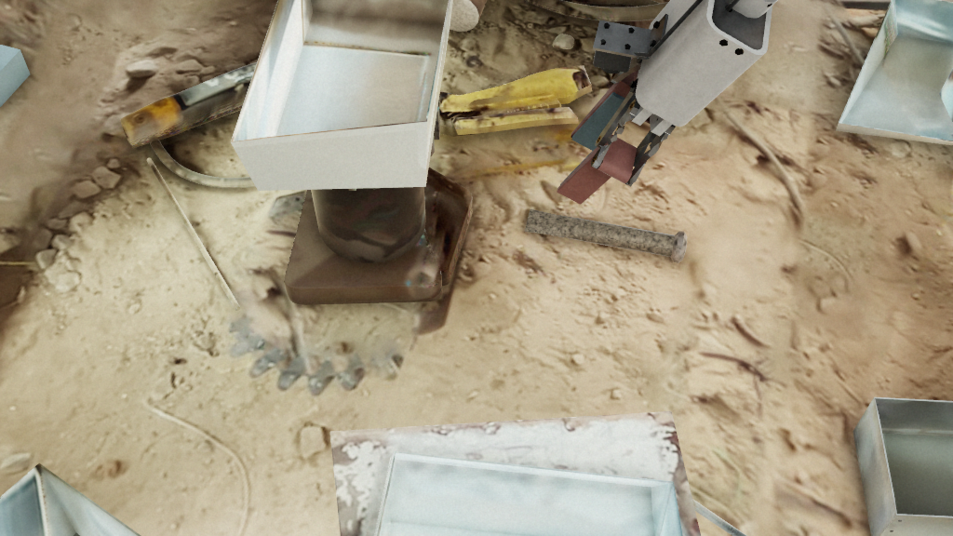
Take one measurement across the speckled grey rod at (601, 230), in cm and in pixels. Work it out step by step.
Actual span ≈ 13.1 cm
Edge pixels: (528, 215), (686, 248)
Span in the image = √((686 - 528)² + (248 - 215)²) = 161 px
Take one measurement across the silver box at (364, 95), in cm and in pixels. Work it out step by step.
Actual span ≈ 12.0 cm
Edge pixels: (245, 95), (439, 95)
Span in the image = 439 - 245 = 194 px
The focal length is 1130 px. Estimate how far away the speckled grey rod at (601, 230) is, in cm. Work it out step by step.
Depth = focal length × actual span / span in the image = 1130 × 13.1 / 161 = 91.9 cm
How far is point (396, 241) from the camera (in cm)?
86.2
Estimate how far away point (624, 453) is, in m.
0.67
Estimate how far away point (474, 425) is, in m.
0.68
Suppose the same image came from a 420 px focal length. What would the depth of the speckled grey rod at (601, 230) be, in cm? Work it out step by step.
Depth = focal length × actual span / span in the image = 420 × 13.1 / 161 = 34.2 cm
